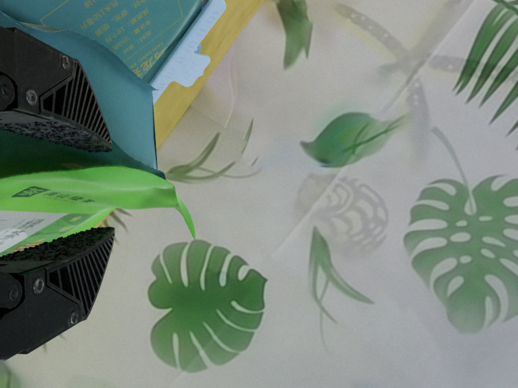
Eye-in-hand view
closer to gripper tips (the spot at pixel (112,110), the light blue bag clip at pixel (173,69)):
spot at pixel (112,110)
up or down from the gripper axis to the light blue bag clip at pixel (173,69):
up
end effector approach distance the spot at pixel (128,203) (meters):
0.067
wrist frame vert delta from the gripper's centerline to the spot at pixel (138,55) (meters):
0.104 up
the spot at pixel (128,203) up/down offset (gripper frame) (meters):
0.010 down
